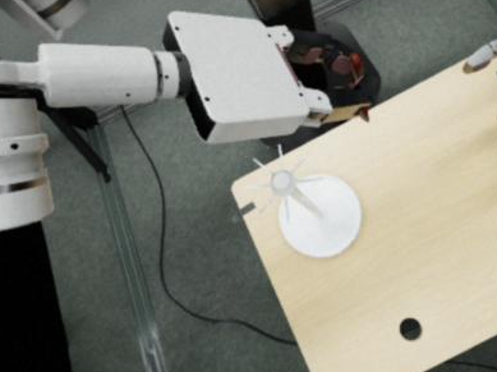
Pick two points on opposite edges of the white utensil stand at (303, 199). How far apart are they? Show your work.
Physical size: about 17.8 cm
Edge pixels: (280, 224), (328, 174)
Apparent size = sqrt((328 - 280)^2 + (224 - 174)^2) = 69 px
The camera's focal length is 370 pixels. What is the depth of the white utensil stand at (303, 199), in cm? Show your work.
Depth = focal length * physical size / apparent size = 370 * 17.8 / 69 = 95.4 cm
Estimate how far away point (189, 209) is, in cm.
165.6
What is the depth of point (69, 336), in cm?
159.4
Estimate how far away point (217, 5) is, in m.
1.932
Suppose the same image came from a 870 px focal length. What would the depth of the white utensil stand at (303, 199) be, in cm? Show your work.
Depth = focal length * physical size / apparent size = 870 * 17.8 / 69 = 224.4 cm
